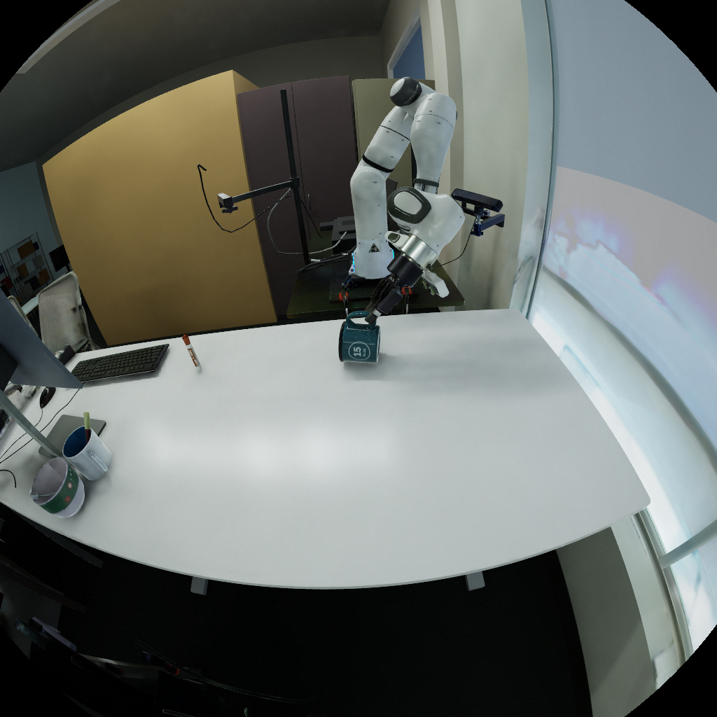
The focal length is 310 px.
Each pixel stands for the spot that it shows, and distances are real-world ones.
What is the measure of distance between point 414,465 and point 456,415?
15.6 centimetres

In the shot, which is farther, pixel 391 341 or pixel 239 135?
pixel 239 135

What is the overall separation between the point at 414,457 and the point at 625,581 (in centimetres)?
82.9

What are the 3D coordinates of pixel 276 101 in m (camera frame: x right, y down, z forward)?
(-0.560, -1.762, 1.543)

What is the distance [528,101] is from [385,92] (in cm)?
120.7

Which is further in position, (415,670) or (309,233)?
(309,233)

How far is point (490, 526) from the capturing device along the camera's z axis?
42.7 centimetres

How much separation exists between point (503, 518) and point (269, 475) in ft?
1.419

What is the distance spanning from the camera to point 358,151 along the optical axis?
1.819m

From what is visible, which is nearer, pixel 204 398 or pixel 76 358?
pixel 204 398

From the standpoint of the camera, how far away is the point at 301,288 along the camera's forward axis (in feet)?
3.749

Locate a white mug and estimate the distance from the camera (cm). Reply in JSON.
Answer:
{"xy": [91, 463], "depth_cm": 48.9}

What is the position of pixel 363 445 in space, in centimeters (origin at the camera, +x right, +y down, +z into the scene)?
(1.0, 17.1, 58.8)

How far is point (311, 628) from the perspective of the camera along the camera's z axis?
2.822 ft

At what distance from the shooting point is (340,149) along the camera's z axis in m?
1.806

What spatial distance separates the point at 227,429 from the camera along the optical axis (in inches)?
25.08

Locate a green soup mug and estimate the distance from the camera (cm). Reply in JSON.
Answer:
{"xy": [71, 489], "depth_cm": 41.3}

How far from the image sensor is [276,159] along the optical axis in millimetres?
1818

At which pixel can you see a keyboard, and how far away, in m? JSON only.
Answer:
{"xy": [127, 366], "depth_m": 0.823}

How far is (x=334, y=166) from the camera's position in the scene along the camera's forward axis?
188.2cm

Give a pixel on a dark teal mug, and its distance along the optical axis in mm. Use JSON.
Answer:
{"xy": [353, 341], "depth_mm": 726}
